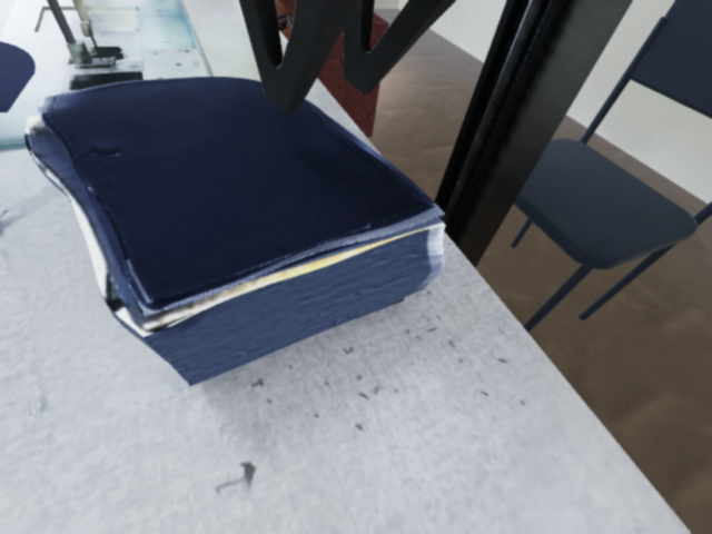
What is the true 3D distance from the spot at (362, 33) to the spot at (96, 112)? (Unit: m)
Answer:
0.117 m
The spot at (122, 112) further away than the spot at (330, 258)?
Answer:
yes
Tell me the distance from the camera to the spot at (261, 17). (Unit: m)
Answer:
0.103 m
How far away from the viewer does the spot at (58, 65) sit? (Unit: m)
Answer:
0.309 m
Between the spot at (122, 112) and the spot at (220, 337), how far is it? (Unit: m)
Answer:
0.111 m
What's the range from the camera to the spot at (220, 337)? (Unit: m)
Answer:
0.111 m
